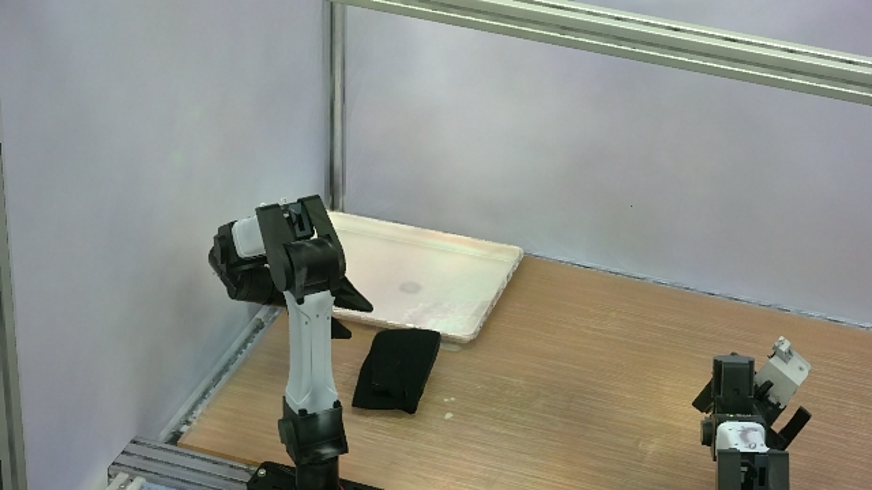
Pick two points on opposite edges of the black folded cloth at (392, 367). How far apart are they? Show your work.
Physical span ≈ 10.6 cm
Opposite edges: (365, 359), (427, 379)
Span in pixels = sqrt((427 - 365)^2 + (379 - 359)^2) = 65 px
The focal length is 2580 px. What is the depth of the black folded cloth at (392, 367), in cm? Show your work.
Distance = focal length * physical span / span in pixels = 2580 * 10.6 / 65 = 420.7 cm
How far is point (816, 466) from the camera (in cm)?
386.7
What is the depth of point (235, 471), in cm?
382.7
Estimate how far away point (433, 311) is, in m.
4.201
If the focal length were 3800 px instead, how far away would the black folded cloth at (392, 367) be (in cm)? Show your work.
Distance = focal length * physical span / span in pixels = 3800 * 10.6 / 65 = 619.7 cm
